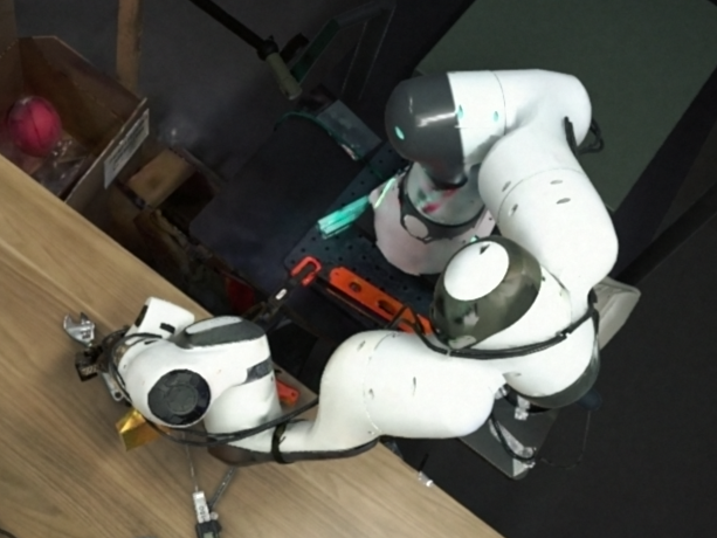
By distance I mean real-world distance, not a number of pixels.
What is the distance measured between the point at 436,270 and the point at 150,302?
446mm

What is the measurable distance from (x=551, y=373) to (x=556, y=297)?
81mm

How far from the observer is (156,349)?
1320 mm

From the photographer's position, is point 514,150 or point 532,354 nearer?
point 532,354

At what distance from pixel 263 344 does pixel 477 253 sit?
1.196 ft

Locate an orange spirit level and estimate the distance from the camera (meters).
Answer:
(384, 314), 1.602 meters

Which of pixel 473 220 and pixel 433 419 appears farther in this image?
pixel 473 220

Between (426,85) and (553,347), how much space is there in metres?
0.374

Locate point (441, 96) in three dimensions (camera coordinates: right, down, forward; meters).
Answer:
(0.097, -0.201, 1.299)

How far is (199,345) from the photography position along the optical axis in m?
1.310

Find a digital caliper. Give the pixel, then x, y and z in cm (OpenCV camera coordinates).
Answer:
(204,537), at (-21.4, 37.2, 154.7)

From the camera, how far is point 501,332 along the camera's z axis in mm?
1075

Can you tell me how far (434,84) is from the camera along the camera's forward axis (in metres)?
1.307

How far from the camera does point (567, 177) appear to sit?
1.176 metres

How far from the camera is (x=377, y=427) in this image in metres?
1.168

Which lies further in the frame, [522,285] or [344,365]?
[344,365]

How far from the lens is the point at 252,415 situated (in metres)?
1.333

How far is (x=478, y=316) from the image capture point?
106.1 cm

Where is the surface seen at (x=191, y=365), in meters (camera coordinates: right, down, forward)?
(-0.190, 0.110, 1.267)
